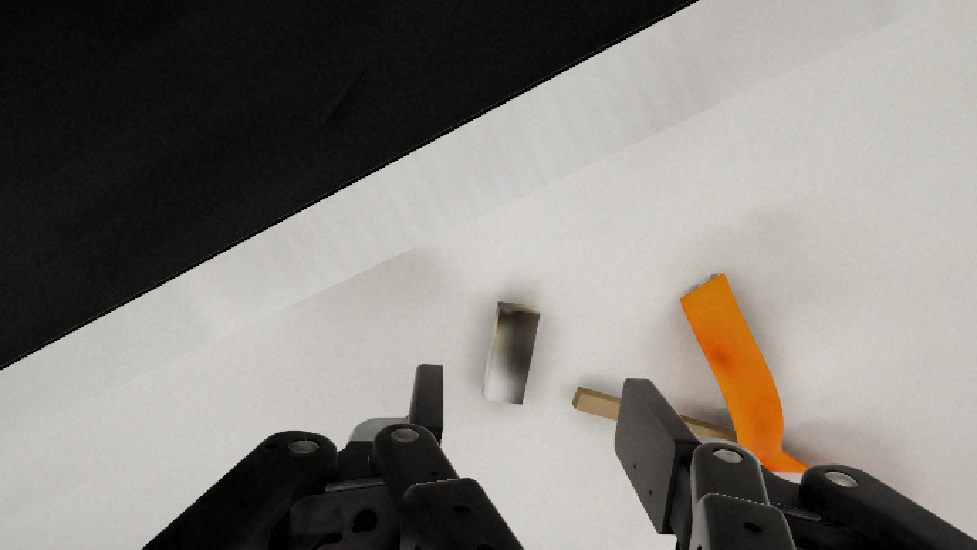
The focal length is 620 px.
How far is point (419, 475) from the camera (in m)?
0.105
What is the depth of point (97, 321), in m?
0.216
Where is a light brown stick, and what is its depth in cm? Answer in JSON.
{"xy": [605, 408], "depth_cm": 21.8}
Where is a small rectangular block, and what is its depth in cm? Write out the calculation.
Location: (516, 357)
Edge pixels: (502, 402), (519, 304)
Apparent size = sqrt((519 - 502)^2 + (402 - 304)^2) = 99 px
True size: about 3.5 cm
Depth = focal length * true size / apparent size = 620 * 3.5 / 99 = 21.9 cm
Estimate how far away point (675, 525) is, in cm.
12.8
